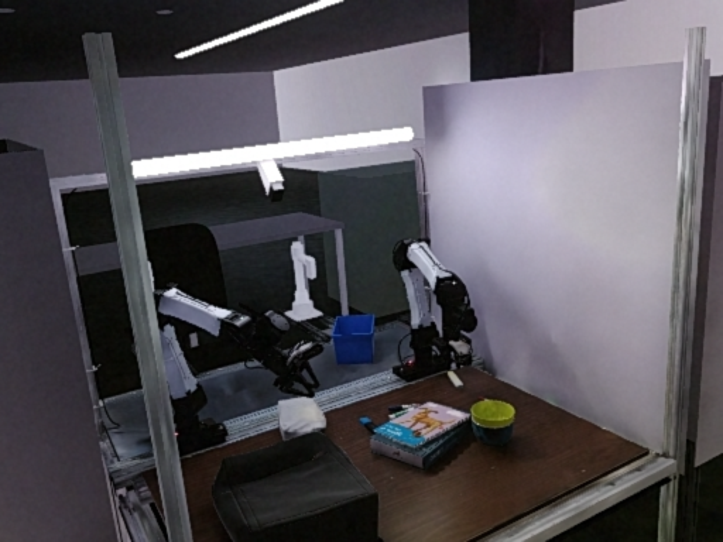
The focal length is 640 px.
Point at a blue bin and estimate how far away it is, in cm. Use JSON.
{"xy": [348, 332], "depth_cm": 244.4}
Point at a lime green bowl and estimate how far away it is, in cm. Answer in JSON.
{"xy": [483, 411], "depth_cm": 174.9}
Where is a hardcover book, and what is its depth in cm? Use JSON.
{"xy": [434, 448], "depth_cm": 162.5}
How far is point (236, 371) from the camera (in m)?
2.29
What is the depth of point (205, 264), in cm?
332.7
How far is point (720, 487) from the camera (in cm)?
267.7
